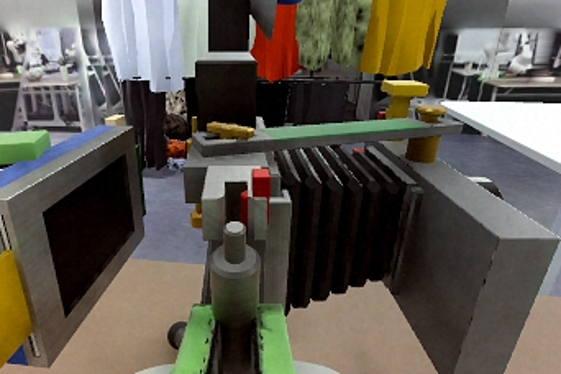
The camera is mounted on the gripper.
Query: Fingertips: closer than 40 millimetres to the long green strip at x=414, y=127? (Y/N)
Result: N
